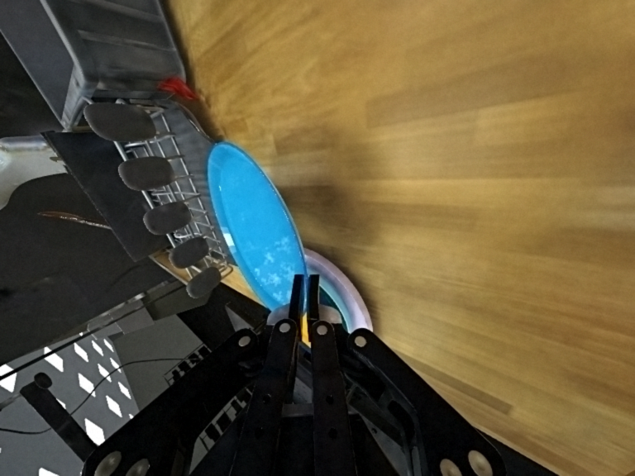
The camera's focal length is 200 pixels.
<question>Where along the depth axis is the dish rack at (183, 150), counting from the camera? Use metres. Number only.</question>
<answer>0.354</answer>
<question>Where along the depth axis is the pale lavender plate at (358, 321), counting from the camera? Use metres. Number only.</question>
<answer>0.297</answer>
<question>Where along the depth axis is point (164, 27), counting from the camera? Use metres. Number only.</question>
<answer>0.258</answer>
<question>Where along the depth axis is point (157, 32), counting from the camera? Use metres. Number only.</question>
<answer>0.256</answer>
